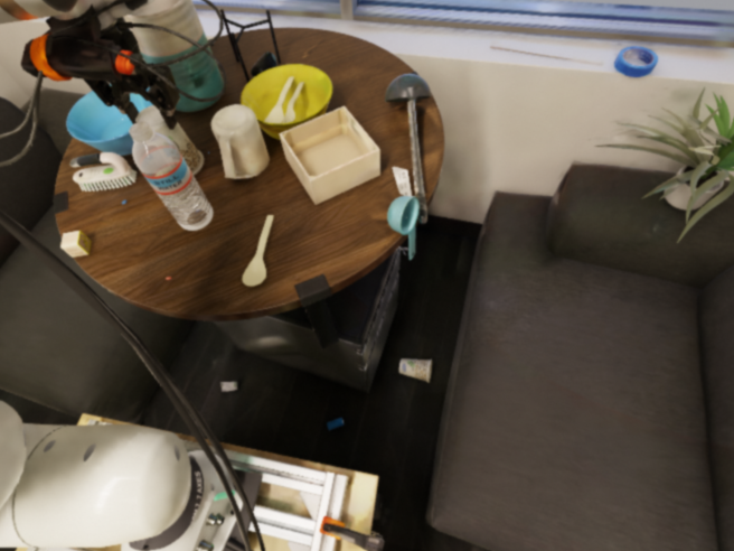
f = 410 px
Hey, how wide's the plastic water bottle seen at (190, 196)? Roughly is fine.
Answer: Around 6 centimetres
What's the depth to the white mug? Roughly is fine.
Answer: Around 68 centimetres
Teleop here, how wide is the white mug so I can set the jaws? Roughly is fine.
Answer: Around 8 centimetres
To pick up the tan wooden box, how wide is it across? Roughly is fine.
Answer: Around 15 centimetres
